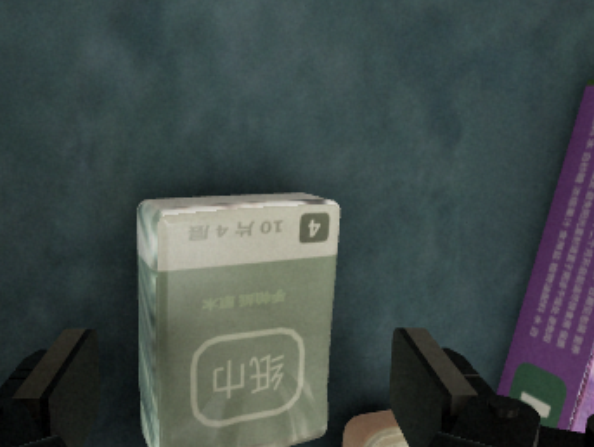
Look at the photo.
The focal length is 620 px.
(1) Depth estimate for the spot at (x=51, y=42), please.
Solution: Its depth is about 15.1 cm.
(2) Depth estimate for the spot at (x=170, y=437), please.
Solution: Its depth is about 16.2 cm.
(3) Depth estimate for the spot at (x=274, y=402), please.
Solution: Its depth is about 17.4 cm.
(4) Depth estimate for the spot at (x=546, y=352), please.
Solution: Its depth is about 22.8 cm.
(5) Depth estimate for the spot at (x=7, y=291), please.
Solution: Its depth is about 15.8 cm.
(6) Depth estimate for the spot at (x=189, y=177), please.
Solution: Its depth is about 17.4 cm.
